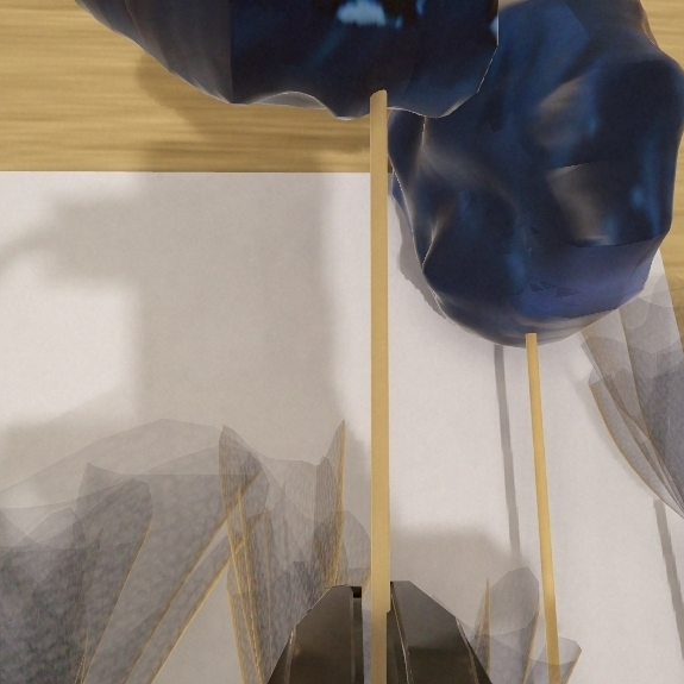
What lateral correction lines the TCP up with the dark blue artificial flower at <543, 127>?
I'd say 32 millimetres to the right.
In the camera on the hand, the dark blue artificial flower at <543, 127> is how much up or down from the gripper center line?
Jog 66 millimetres up.
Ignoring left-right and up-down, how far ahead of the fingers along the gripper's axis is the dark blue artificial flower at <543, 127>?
53 millimetres in the pointing direction.
